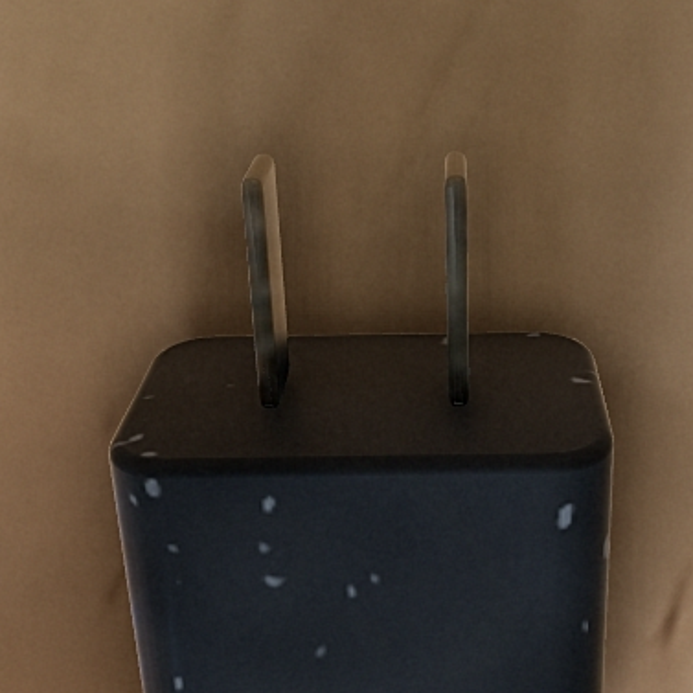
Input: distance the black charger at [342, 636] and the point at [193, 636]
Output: 1.0 cm
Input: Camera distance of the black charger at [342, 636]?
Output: 8.3 cm
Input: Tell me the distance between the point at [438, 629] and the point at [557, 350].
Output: 2.2 cm
